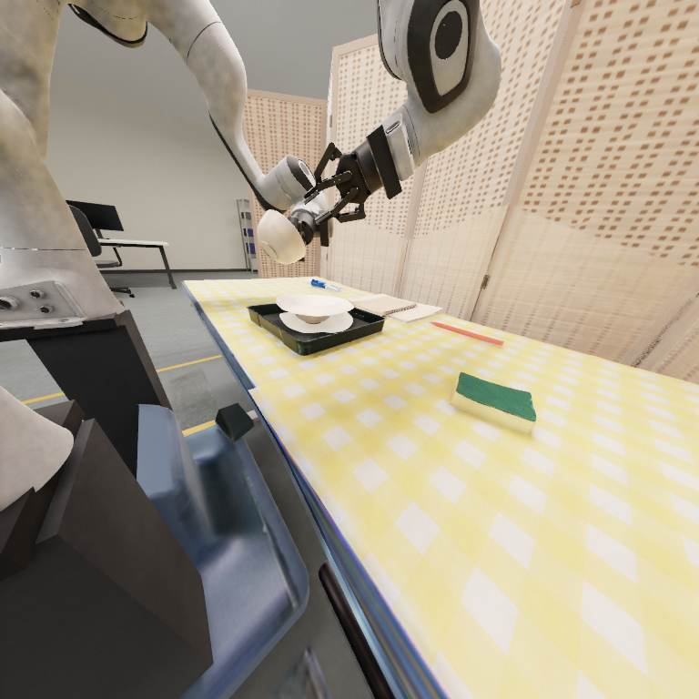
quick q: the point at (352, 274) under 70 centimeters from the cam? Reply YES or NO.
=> NO.
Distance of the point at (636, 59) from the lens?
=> Roughly 45.8 centimeters.
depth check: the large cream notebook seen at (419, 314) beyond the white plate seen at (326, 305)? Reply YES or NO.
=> YES.
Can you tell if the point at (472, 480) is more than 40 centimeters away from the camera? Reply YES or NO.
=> NO.
